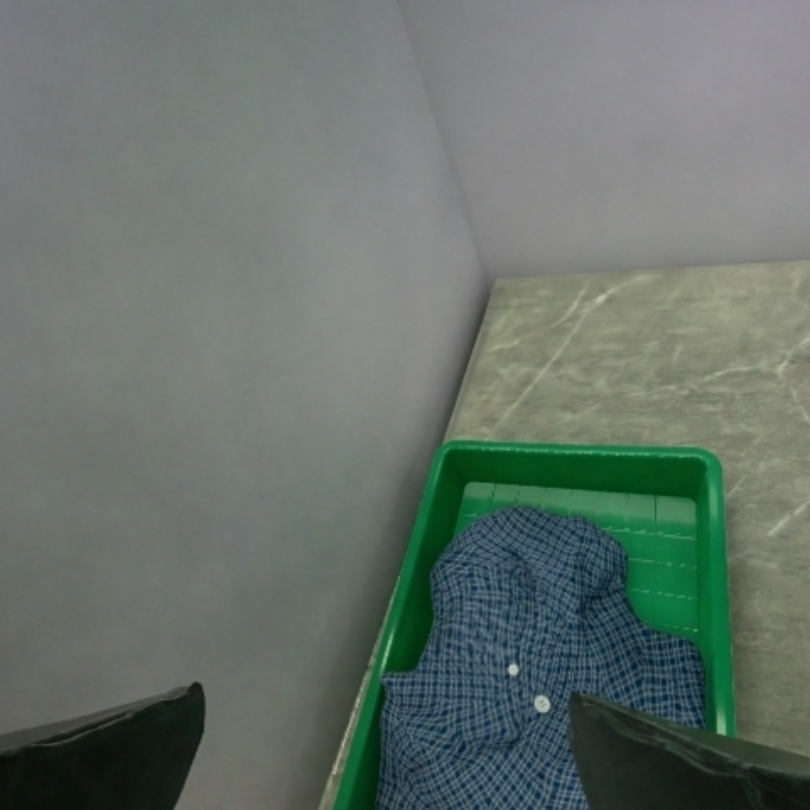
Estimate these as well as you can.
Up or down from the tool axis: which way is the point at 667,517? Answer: down
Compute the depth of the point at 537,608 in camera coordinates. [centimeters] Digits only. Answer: 42.2
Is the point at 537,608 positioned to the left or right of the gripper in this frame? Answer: right
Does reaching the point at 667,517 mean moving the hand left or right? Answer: right
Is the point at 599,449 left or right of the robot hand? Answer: right
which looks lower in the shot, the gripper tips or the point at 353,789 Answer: the point at 353,789
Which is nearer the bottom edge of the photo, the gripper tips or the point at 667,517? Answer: the gripper tips
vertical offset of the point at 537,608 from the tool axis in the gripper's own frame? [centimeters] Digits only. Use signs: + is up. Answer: -19.6
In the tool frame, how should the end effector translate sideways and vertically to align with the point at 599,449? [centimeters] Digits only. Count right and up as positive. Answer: (17.4, -10.9)
